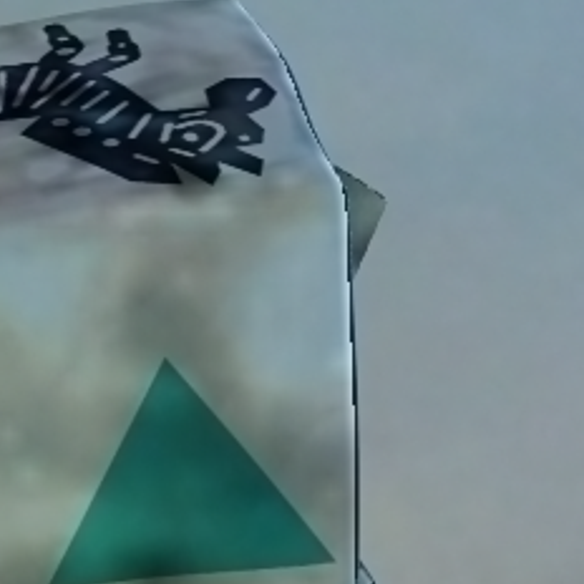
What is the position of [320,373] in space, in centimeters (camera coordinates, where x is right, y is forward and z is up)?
(0.5, 56.2, -1.4)

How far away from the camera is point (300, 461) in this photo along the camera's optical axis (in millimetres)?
570

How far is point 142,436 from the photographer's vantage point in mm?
560

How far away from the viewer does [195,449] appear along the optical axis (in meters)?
0.564

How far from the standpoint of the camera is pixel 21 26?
598 millimetres

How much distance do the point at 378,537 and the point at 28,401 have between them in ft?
1.148

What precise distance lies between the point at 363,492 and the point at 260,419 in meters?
0.348

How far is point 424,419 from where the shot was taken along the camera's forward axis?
0.939 meters

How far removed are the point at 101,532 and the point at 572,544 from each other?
0.341 m

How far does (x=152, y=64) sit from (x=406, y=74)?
1.751 feet

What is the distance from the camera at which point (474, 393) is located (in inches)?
37.45

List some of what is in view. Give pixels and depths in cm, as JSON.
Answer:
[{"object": "soft block", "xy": [44, 456], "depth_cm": 55.7}]

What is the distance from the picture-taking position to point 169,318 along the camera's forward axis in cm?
55.0

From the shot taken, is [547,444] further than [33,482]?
Yes

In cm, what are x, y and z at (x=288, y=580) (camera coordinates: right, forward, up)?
(-0.1, 58.4, -4.9)

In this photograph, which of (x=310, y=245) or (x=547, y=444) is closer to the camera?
(x=310, y=245)

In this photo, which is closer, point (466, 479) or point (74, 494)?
point (74, 494)

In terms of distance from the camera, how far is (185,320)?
55.1 centimetres
